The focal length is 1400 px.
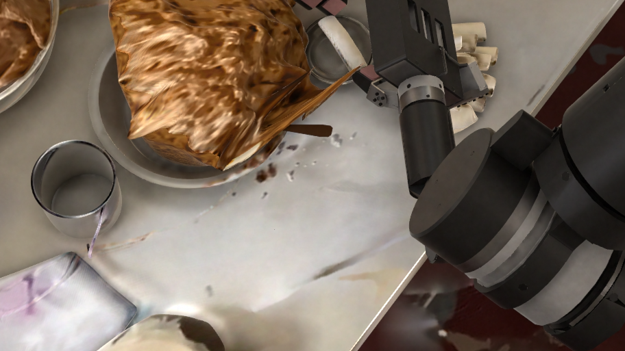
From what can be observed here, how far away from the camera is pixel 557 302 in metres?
0.996

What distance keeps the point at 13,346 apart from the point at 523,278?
26.94 inches

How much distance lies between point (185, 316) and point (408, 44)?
0.378 m

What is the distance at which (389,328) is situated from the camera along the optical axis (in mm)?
2346

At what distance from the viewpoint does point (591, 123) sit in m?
0.928

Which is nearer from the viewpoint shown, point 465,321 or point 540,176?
point 540,176

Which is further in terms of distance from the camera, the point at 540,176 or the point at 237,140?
the point at 237,140

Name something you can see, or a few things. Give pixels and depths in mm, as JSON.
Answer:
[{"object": "steel cup", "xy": [83, 182], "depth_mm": 1547}, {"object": "utensil", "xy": [321, 130], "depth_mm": 1479}, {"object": "roll", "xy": [338, 41], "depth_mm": 1556}]

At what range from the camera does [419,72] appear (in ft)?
4.500

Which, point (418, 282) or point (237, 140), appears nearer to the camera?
point (237, 140)

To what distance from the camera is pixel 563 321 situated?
101.7 cm

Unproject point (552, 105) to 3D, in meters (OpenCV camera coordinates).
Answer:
(0.428, -0.126, 2.489)

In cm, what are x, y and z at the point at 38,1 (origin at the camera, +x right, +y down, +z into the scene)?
(-30.2, -19.2, 153.4)

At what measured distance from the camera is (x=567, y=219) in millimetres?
954

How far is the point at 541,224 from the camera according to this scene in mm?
983

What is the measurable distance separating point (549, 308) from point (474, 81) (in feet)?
1.579

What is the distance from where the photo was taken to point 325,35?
160.8 centimetres

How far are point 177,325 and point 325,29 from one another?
369 millimetres
